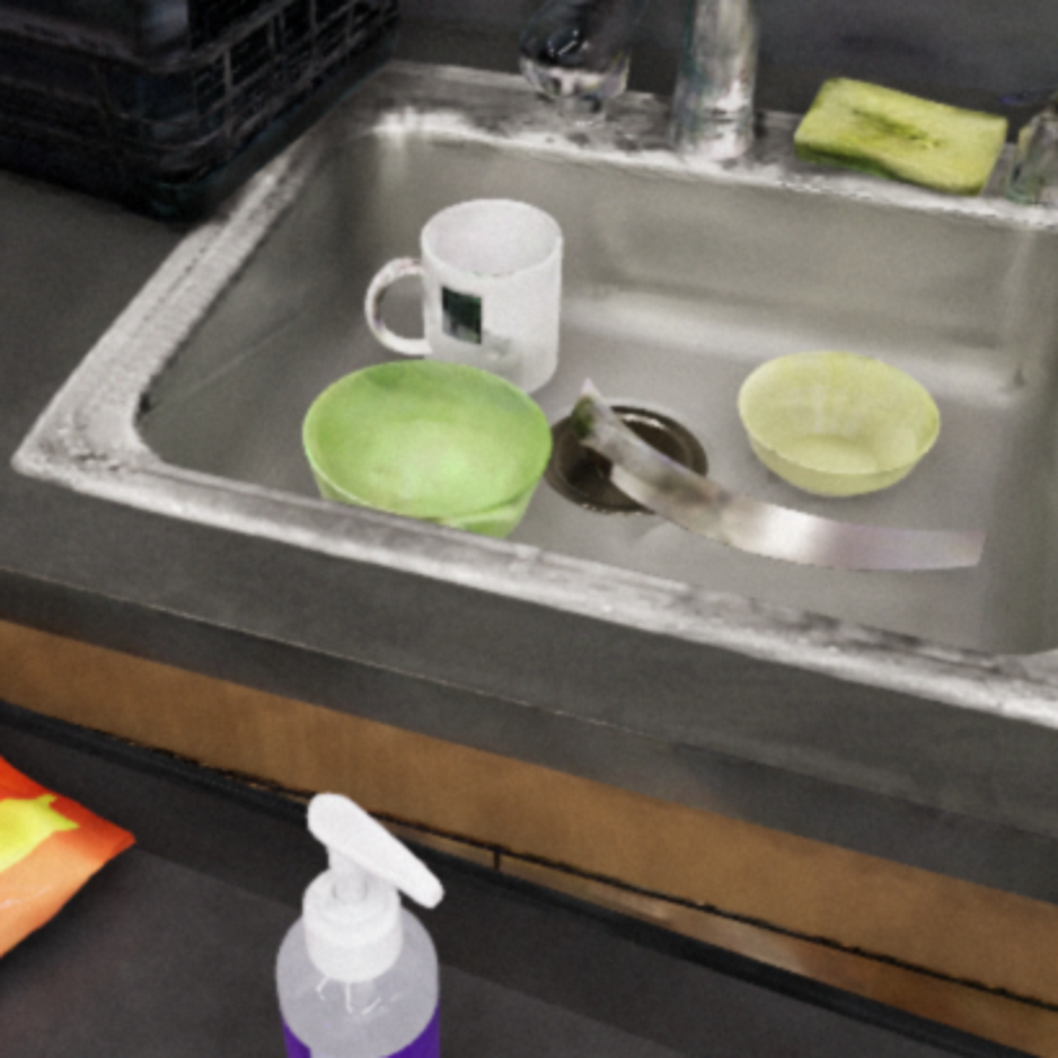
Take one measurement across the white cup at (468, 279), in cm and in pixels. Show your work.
Actual size ~ 10.4 cm
Edge pixels: (399, 258), (558, 308)
Size in pixels = sqrt((558 - 399)**2 + (308 - 258)**2) = 167 px
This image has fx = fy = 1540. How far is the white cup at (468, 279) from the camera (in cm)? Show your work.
Depth = focal length * actual size / size in pixels = 1540 * 10.4 / 167 = 95.9 cm
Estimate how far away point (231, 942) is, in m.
0.615
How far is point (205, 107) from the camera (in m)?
1.026
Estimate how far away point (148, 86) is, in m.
0.882
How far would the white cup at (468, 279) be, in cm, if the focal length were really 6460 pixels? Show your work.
Depth = focal length * actual size / size in pixels = 6460 * 10.4 / 167 = 402.3 cm
